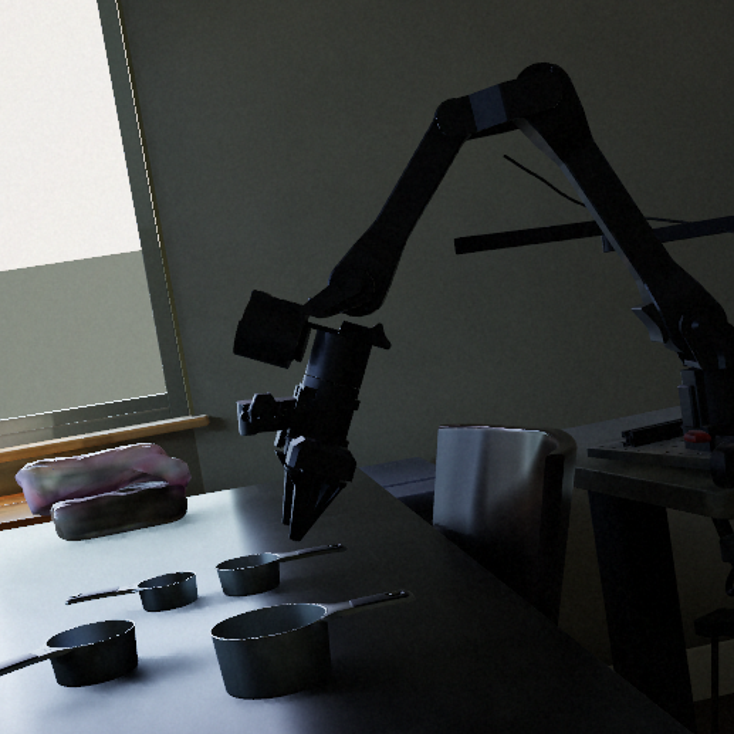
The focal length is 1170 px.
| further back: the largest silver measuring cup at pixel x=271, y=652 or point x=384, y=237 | point x=384, y=237 |
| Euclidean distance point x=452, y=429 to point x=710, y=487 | 38 centimetres |
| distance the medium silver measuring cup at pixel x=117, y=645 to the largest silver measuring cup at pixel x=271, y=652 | 18 centimetres |
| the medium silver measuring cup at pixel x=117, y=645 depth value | 92 centimetres |
